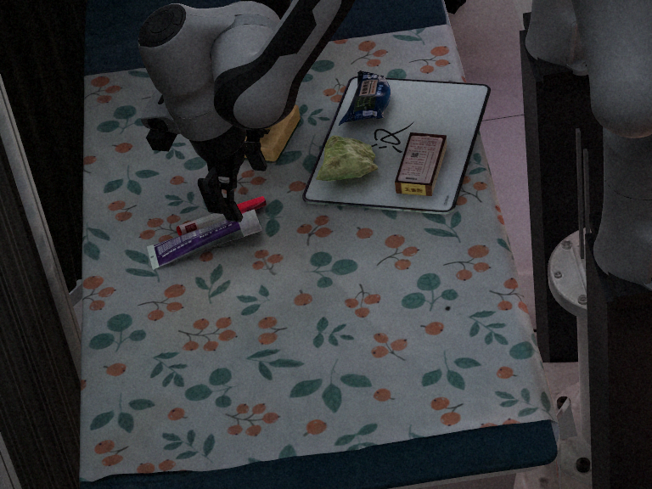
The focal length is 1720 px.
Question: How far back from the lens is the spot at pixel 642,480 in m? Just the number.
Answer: 2.58

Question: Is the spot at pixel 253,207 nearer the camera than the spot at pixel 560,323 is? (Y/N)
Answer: Y

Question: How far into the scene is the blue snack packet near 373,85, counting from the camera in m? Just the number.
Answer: 2.68

